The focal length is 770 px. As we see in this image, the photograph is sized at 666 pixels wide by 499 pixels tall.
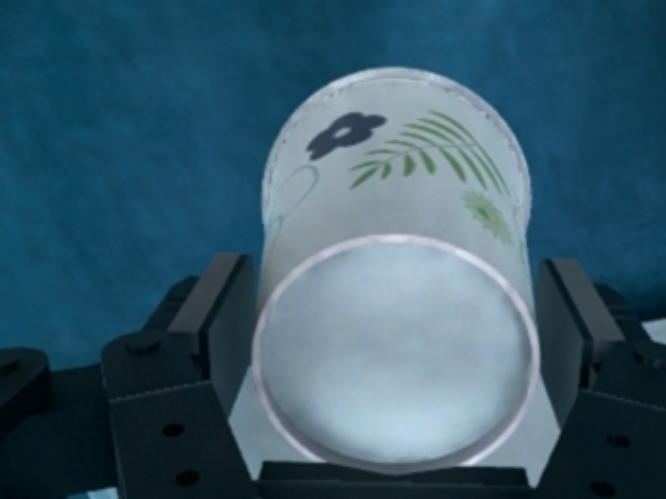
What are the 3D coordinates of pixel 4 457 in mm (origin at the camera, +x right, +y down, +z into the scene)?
(-45, 29, 110)

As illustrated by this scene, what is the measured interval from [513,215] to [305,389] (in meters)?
0.056

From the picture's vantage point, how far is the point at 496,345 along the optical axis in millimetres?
135

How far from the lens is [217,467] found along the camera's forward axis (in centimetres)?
8.1

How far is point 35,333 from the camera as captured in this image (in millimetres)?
357

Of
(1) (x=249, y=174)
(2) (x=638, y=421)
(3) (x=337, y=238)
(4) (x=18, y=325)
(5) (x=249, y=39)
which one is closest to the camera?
(2) (x=638, y=421)

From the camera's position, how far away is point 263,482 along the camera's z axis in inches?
3.48

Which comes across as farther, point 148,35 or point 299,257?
point 148,35

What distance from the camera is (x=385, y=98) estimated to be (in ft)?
0.591

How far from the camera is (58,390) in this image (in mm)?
115

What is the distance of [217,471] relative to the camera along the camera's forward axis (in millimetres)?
81

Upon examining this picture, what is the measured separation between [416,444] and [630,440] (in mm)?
65

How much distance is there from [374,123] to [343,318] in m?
0.052

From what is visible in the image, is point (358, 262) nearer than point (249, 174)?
Yes

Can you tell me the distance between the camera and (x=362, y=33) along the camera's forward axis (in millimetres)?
298

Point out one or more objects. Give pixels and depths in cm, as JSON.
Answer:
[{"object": "paper cup", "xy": [385, 354], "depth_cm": 13.7}]

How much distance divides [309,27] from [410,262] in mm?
192

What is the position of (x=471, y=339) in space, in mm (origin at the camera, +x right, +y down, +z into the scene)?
(24, 16, 135)
